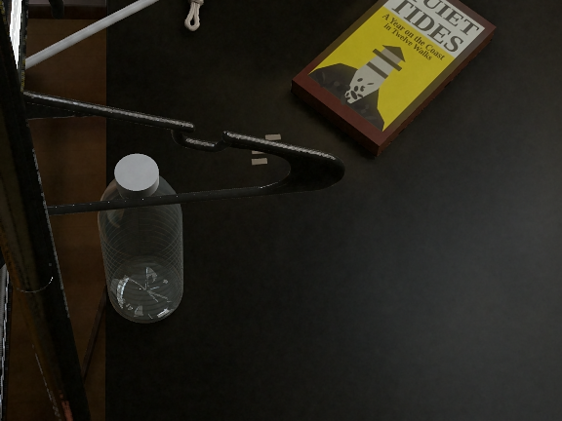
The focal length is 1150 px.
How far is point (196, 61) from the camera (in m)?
1.08
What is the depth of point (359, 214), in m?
1.02
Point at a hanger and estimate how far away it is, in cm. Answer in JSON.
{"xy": [105, 23], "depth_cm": 84.2}
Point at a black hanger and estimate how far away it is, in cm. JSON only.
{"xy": [304, 175], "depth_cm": 78.6}
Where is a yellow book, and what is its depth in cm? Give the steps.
Location: (430, 49)
Opposite edges: (355, 22), (434, 99)
Apparent size = sqrt((434 - 355)^2 + (99 - 22)^2) = 110 px
Actual size: about 10.7 cm
Depth = focal length * actual size / apparent size = 1150 * 10.7 / 110 = 111.9 cm
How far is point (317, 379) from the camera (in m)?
0.94
